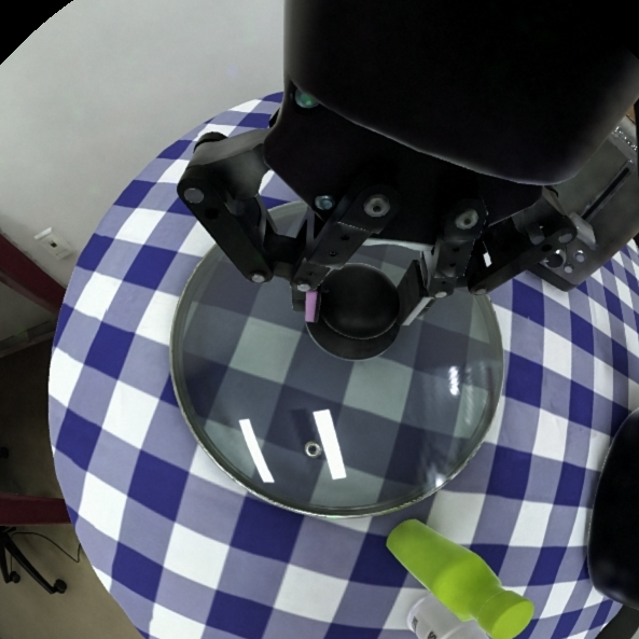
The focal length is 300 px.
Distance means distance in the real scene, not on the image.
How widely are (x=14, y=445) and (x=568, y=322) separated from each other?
5.895ft

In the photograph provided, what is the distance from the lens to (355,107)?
0.04 meters

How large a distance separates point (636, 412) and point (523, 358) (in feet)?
0.60

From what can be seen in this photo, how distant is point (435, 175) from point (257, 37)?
0.54 metres

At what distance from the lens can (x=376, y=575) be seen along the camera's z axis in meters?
0.15

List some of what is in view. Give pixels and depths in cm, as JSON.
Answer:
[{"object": "green bottle", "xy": [427, 546], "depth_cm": 11.9}, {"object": "black pot", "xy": [612, 518], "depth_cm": 12.5}]

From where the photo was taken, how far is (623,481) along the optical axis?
13.6 centimetres

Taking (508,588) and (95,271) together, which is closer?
(508,588)

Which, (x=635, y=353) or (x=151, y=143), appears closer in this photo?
(x=635, y=353)

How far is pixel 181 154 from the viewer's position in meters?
0.30

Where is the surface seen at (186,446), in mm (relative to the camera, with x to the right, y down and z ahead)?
(-93, 87, 180)

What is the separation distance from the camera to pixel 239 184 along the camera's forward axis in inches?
3.14

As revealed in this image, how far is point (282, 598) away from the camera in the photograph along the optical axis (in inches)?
5.50

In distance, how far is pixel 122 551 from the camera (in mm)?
141

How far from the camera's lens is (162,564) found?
0.14 m

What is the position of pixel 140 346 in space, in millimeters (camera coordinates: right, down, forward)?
(-142, 18, 206)

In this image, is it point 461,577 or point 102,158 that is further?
point 102,158

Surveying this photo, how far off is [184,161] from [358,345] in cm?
29.7
